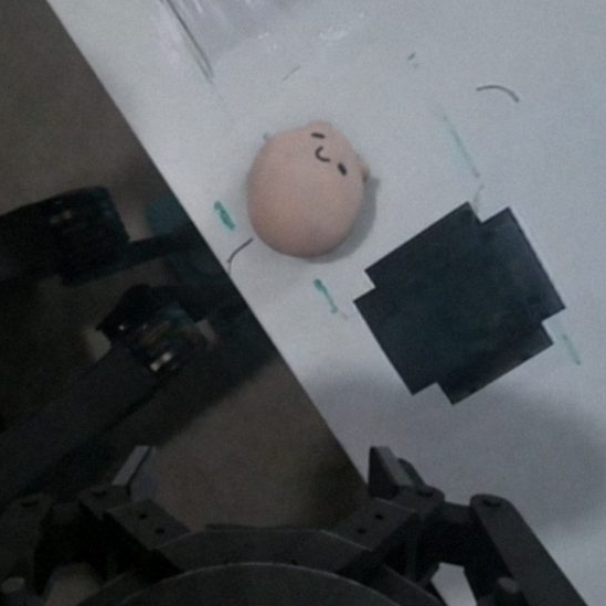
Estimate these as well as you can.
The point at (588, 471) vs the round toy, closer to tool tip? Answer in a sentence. Of the two candidates, the point at (588, 471) and the round toy, the one nearest the TCP is the round toy.
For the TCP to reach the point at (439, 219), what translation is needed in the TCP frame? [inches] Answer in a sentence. Reaching the point at (439, 219) means the fingers travel 5.9 in right, 4.6 in up and 9.6 in forward.
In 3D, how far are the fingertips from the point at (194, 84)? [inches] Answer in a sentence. The straight-line distance between the gripper tips and the point at (194, 84) is 13.2 in.
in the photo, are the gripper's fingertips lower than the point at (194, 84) Yes.
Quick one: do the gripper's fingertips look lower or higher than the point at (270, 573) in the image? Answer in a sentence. The gripper's fingertips are higher in the image.
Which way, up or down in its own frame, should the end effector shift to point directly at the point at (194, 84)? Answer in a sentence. In the tool frame, pointing straight at the point at (194, 84) requires the gripper to move up.
